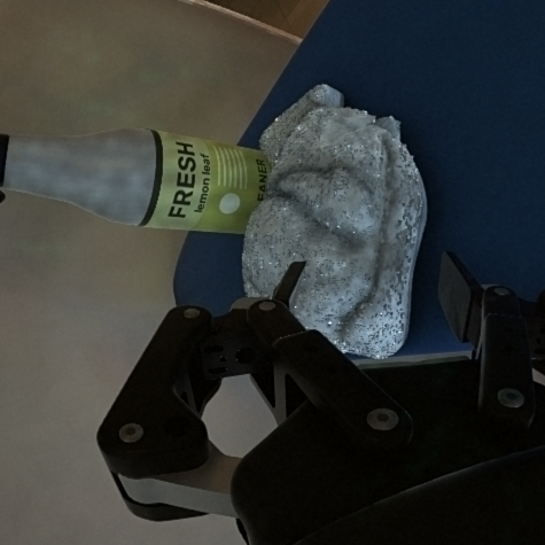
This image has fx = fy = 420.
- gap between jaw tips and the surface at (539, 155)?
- Approximately 3.8 inches.
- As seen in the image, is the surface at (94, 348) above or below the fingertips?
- Below.
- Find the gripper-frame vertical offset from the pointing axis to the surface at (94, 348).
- 6.4 inches down.
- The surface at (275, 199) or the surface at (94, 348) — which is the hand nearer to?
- The surface at (275, 199).
